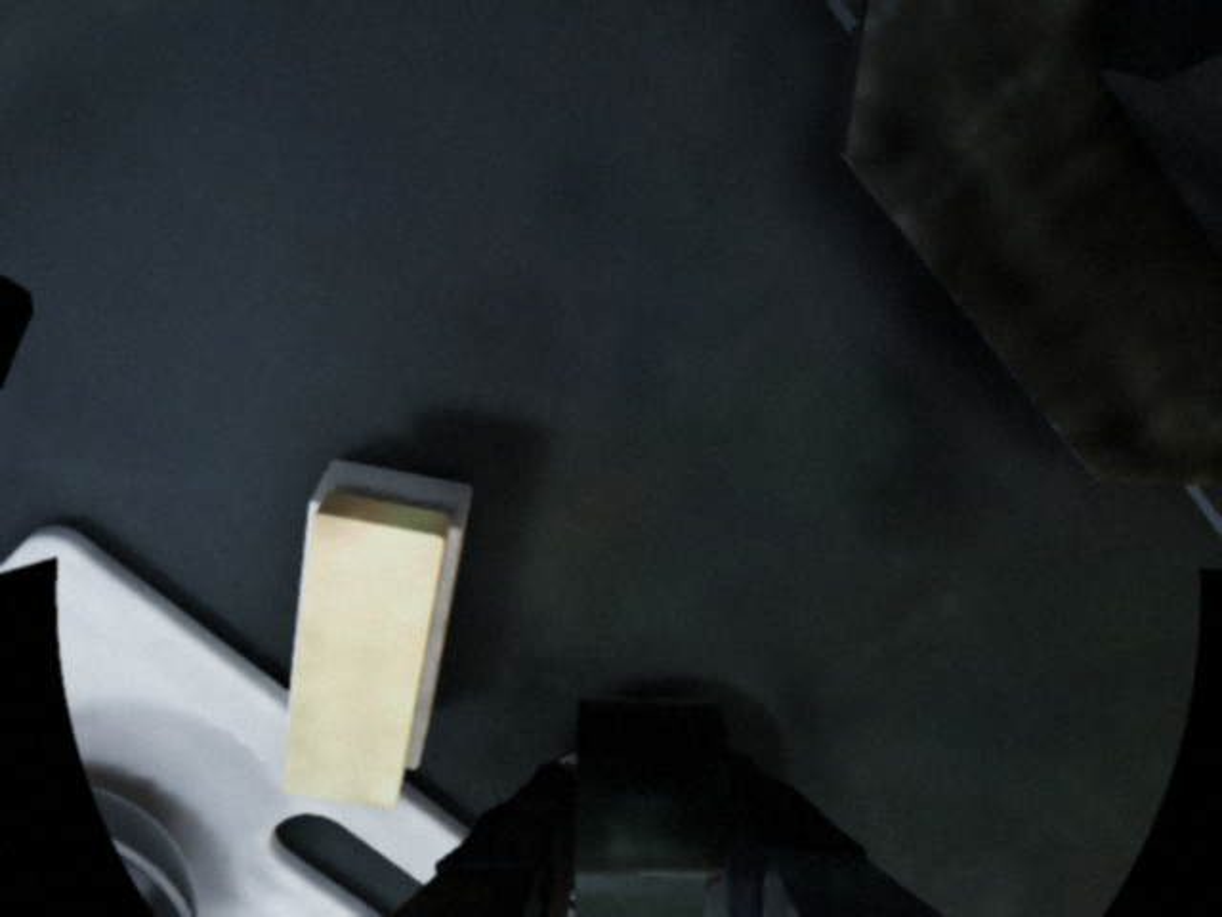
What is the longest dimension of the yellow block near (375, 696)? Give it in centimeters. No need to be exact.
8 cm.
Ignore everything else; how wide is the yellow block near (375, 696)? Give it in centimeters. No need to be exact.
3 cm.
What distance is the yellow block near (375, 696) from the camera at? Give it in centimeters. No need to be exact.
22 cm.
